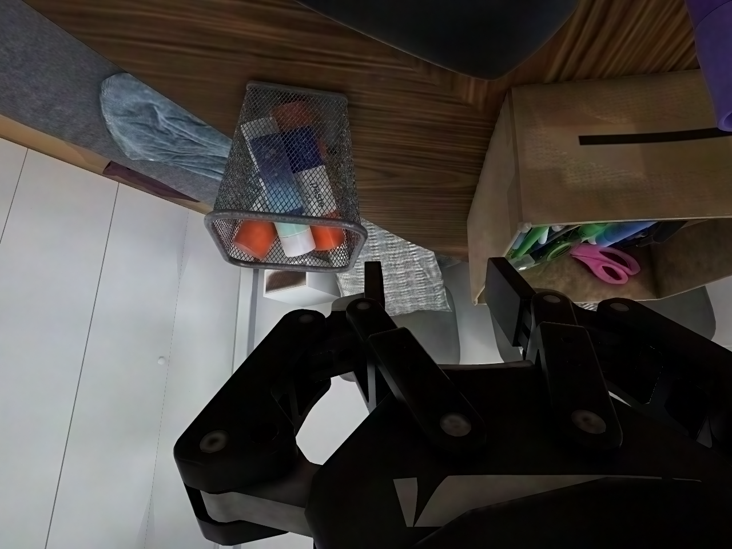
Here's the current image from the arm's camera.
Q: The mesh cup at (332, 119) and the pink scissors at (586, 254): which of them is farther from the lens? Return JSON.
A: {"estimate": "pink scissors"}
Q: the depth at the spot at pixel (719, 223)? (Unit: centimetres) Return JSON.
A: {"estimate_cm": 33}
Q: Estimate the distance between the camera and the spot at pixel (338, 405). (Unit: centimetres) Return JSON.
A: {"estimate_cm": 195}
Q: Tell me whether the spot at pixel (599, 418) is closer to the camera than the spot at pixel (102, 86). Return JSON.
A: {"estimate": true}
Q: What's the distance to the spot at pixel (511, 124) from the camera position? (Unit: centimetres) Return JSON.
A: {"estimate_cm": 25}
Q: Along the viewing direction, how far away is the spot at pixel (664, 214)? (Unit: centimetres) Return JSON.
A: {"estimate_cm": 22}
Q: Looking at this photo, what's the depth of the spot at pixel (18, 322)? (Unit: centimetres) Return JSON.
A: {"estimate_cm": 153}
